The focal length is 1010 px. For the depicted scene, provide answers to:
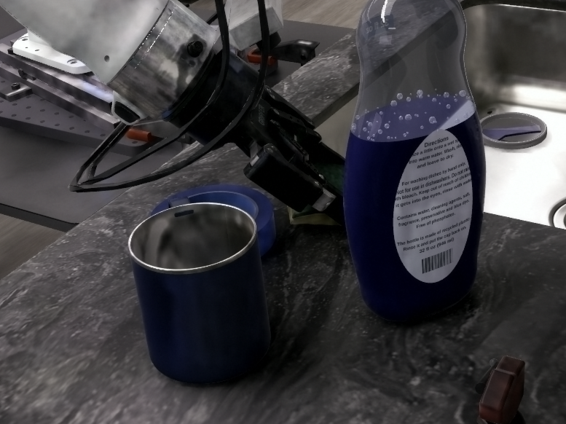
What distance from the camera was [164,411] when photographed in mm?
677

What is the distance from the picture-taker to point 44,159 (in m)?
1.214

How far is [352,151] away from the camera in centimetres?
67.2

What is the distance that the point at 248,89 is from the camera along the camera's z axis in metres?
0.801

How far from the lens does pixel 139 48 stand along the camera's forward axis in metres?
0.763

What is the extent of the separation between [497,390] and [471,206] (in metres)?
0.176

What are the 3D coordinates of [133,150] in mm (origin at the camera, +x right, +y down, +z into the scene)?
(-175, -72, 1189)

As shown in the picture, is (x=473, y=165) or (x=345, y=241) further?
(x=345, y=241)

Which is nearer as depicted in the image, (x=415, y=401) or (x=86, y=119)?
(x=415, y=401)

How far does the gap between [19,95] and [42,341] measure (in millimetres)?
656

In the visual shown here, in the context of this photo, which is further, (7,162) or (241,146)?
(7,162)

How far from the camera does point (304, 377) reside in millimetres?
693

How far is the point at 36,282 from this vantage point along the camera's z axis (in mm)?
831

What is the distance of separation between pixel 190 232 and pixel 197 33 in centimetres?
16.2

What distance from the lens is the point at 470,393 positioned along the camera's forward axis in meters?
0.662

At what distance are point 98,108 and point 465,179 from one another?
0.635 meters

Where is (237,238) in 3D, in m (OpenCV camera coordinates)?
(-0.033, 0.019, 0.722)
